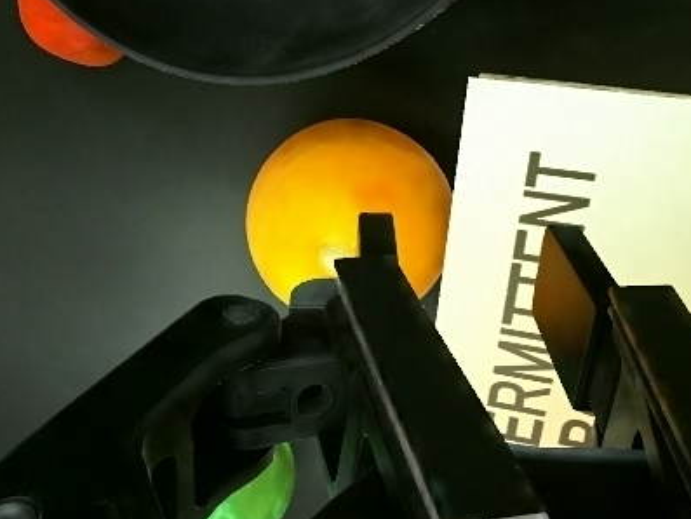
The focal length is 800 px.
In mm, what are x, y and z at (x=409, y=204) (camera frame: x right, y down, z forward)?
(21, -18, 266)

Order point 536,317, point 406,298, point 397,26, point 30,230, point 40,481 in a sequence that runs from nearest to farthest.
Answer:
1. point 40,481
2. point 406,298
3. point 536,317
4. point 397,26
5. point 30,230

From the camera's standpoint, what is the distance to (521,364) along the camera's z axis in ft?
0.931

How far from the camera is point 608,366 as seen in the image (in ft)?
0.439

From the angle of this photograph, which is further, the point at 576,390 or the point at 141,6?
the point at 141,6

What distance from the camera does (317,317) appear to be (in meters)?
0.131

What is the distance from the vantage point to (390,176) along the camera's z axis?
0.865 feet

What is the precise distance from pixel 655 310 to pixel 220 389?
6.4 centimetres

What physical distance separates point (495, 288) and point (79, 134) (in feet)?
0.612

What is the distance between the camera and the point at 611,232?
25.8 cm

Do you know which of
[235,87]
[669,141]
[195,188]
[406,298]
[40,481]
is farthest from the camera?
[195,188]

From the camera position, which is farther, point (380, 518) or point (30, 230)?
point (30, 230)

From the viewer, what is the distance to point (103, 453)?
9.0cm

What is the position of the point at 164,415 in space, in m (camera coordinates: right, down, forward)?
(-0.022, 0.019, 0.099)

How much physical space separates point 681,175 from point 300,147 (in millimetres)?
120

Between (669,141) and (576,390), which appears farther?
(669,141)

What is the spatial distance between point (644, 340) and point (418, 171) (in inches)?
6.64

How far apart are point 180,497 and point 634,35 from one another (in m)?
0.229

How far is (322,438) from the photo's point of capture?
0.411ft

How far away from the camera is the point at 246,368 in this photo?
0.386 feet

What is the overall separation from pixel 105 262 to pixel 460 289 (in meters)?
0.169

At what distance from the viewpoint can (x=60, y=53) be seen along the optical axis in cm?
28.7

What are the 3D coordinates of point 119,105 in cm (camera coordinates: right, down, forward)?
(-9.3, -6.3, 32.7)
